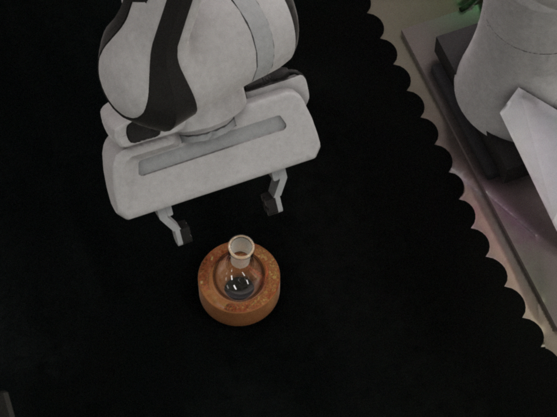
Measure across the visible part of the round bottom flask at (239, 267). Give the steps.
True span: about 4.8 cm
Edges: (212, 277), (260, 260)
Apparent span = sqrt((260 - 212)^2 + (277 - 260)^2) = 51 px
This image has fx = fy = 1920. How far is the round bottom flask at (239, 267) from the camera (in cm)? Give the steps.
Depth = focal length * true span / apparent span = 1920 * 4.8 / 51 = 180.7 cm
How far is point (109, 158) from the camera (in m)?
1.741
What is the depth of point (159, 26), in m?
1.528
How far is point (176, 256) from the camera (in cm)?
188.3
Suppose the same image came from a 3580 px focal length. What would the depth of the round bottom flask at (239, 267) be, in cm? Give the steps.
Depth = focal length * true span / apparent span = 3580 * 4.8 / 51 = 336.9 cm
